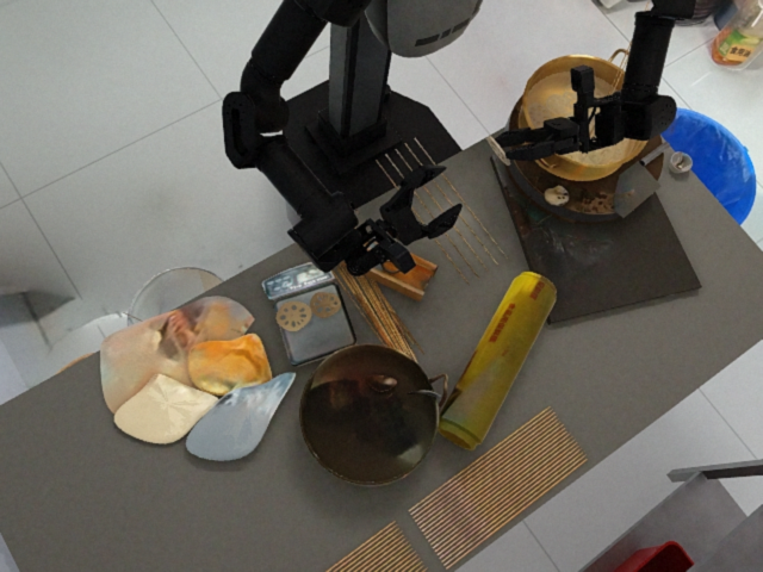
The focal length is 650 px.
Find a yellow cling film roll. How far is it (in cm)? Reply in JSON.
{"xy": [463, 428], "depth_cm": 134.7}
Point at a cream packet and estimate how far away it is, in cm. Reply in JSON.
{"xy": [153, 412], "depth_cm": 137.5}
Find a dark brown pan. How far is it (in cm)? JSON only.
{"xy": [370, 385], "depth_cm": 139.8}
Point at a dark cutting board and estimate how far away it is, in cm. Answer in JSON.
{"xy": [589, 259], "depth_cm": 159.0}
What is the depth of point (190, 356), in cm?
142.7
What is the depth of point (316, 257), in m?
1.24
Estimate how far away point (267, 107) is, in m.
1.23
